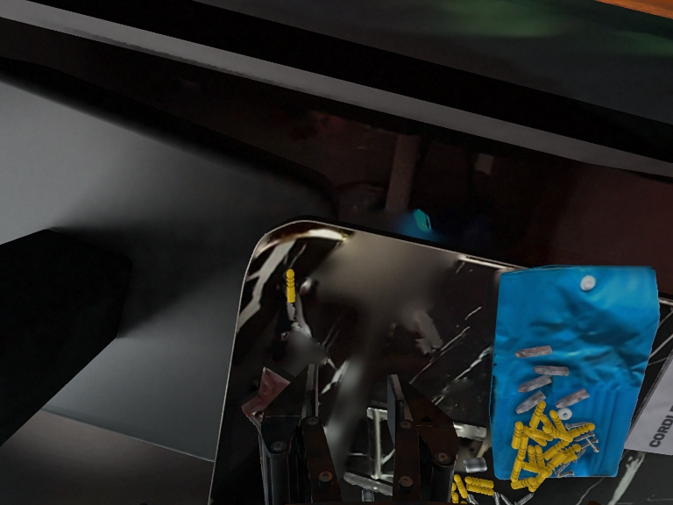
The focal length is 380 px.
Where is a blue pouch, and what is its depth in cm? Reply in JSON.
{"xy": [542, 302], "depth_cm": 25.4}
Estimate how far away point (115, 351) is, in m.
0.65
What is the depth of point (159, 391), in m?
0.67
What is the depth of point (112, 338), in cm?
62.3
